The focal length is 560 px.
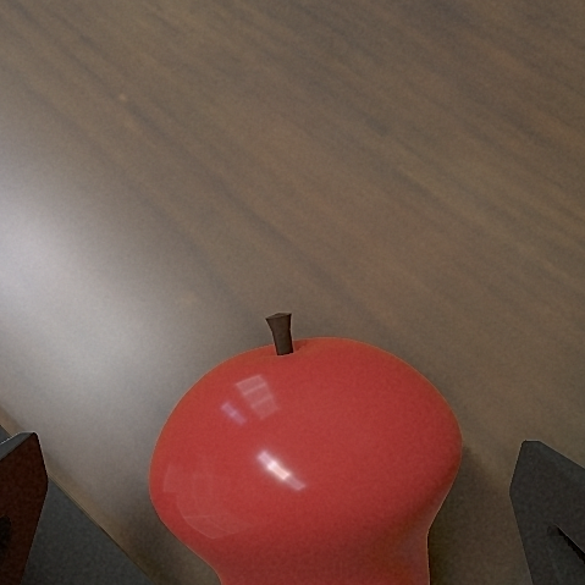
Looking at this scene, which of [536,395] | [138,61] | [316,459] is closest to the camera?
[316,459]

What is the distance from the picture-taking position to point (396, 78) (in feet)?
0.547

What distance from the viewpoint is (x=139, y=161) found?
15.7 centimetres

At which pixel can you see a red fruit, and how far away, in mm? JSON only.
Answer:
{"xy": [345, 470], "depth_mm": 81}

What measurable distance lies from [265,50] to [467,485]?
0.134 m

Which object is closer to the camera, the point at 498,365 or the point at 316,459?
the point at 316,459

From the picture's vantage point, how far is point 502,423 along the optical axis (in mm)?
139

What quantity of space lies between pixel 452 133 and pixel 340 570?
0.404ft

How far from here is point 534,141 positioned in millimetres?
162

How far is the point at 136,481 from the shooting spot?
0.132m

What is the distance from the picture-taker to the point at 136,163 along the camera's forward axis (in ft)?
0.513

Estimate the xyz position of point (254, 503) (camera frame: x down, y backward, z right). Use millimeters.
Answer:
(30, -80, -5)

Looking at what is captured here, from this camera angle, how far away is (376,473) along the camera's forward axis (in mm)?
82

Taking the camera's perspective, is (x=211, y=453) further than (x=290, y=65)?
No

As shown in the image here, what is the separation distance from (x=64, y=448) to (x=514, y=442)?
10.9 cm

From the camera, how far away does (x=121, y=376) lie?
139 millimetres

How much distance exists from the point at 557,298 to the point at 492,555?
6.6 centimetres

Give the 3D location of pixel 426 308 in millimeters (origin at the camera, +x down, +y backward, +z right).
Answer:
(4, -147, 35)
